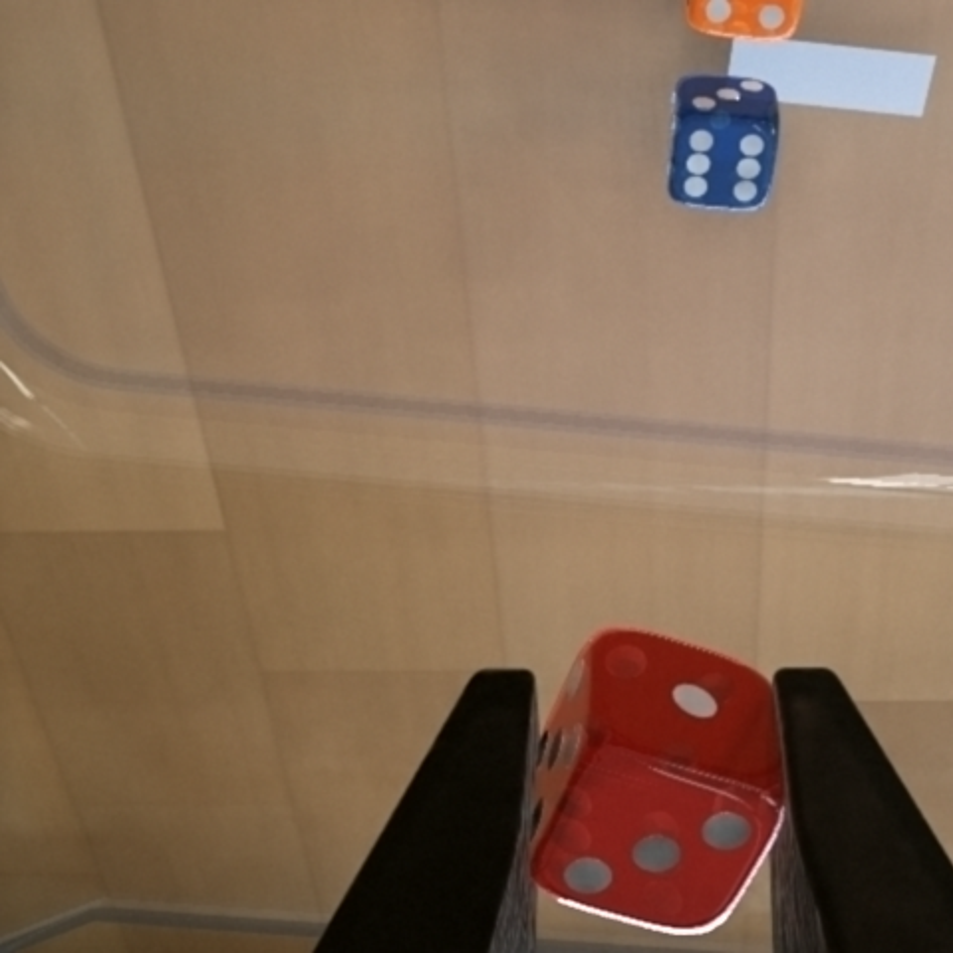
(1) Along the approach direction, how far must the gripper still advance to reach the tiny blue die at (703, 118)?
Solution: around 4.3 inches
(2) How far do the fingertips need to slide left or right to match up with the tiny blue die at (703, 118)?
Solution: 0.3 inches to the right
